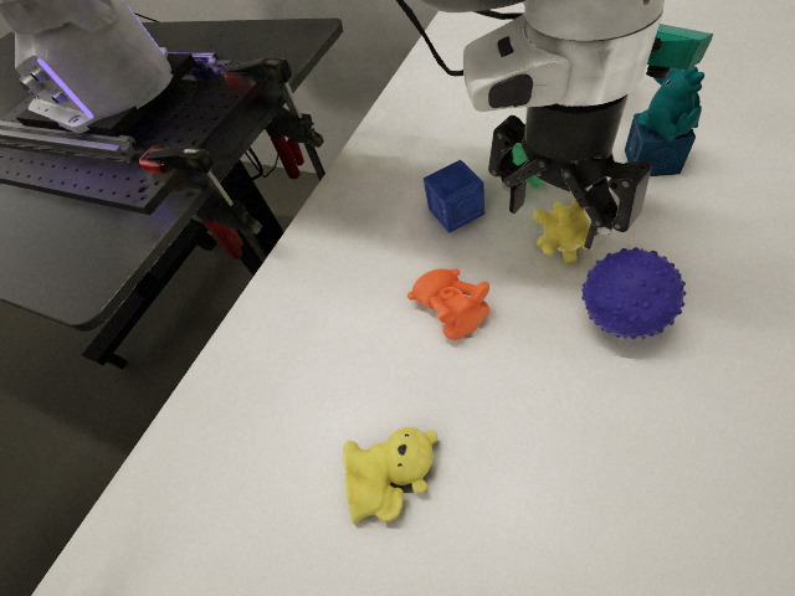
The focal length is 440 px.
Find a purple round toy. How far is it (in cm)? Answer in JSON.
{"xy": [639, 303], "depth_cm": 37.2}
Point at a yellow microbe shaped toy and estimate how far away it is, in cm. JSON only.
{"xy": [567, 229], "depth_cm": 45.8}
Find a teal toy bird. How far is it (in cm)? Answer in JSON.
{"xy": [683, 85], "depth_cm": 45.6}
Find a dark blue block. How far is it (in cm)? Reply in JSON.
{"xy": [662, 159], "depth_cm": 51.6}
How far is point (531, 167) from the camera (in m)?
0.41
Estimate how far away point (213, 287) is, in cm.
145.8
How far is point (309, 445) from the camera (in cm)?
43.3
